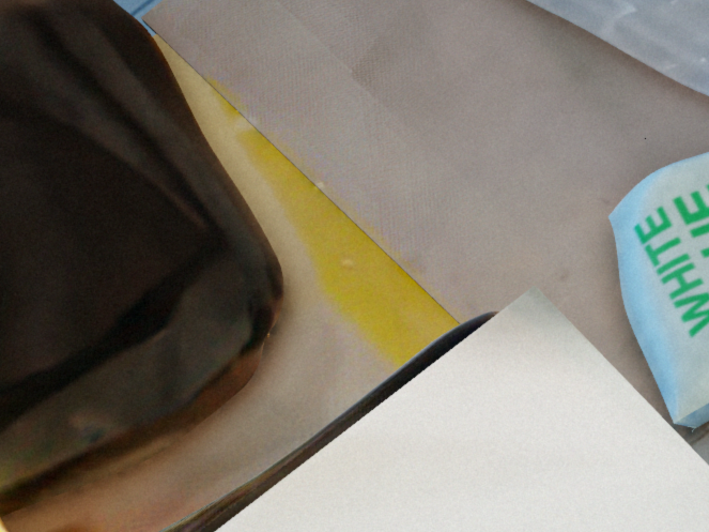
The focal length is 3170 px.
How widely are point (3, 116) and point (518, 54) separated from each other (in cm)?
27.9

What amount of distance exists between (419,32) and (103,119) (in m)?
0.182

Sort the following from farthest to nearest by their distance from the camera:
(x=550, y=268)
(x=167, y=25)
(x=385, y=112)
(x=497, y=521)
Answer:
1. (x=167, y=25)
2. (x=385, y=112)
3. (x=550, y=268)
4. (x=497, y=521)

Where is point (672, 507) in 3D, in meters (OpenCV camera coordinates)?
(0.125, 0.095, 1.243)

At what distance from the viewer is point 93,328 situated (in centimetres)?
157.5

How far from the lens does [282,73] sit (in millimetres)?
1759

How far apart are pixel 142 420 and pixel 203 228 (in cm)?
10.4

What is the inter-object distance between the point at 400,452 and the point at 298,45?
49.2 cm

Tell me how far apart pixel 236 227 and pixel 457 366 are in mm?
315

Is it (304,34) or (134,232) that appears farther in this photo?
(304,34)

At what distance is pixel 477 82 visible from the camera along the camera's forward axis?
1.688 m

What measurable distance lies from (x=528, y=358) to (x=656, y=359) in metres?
0.170

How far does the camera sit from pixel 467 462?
1.302m

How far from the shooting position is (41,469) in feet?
5.233

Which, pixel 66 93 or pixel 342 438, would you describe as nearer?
pixel 342 438

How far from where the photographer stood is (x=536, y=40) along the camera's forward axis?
169.0 cm

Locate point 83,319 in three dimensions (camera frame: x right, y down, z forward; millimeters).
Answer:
(-135, 27, 1580)

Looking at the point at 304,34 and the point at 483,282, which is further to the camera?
the point at 304,34

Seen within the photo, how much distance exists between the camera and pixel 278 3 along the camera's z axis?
5.902 ft

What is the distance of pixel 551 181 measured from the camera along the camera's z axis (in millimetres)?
1618

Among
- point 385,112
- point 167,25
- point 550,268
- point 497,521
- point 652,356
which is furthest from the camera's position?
point 167,25

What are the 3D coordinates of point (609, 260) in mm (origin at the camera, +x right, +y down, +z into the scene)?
(126, -3, 1566)

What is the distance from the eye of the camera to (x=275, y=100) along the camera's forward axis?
1.747 metres
